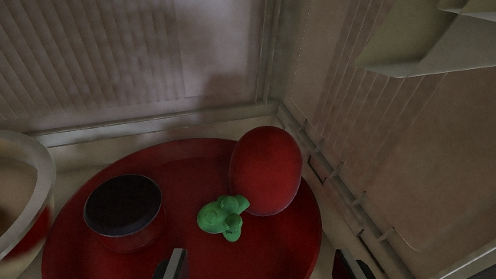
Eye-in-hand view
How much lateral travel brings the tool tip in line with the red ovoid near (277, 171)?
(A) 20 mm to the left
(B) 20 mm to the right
B
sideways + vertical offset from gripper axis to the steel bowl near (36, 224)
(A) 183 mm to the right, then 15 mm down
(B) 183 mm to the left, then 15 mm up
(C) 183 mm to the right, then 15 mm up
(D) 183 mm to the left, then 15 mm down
D
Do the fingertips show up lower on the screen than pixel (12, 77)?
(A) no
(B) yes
B
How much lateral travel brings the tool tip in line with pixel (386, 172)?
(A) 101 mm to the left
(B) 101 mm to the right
B
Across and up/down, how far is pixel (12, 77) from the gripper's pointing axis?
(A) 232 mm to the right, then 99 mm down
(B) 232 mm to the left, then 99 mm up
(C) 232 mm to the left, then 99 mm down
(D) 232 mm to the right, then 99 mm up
B
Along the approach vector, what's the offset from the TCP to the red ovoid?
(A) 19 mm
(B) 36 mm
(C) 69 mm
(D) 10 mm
C
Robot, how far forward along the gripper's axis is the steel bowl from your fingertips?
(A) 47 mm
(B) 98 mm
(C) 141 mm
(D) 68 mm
A
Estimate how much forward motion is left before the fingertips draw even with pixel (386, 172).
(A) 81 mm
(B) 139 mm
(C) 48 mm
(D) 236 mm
C
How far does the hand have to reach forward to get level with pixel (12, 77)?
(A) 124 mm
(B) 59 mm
A
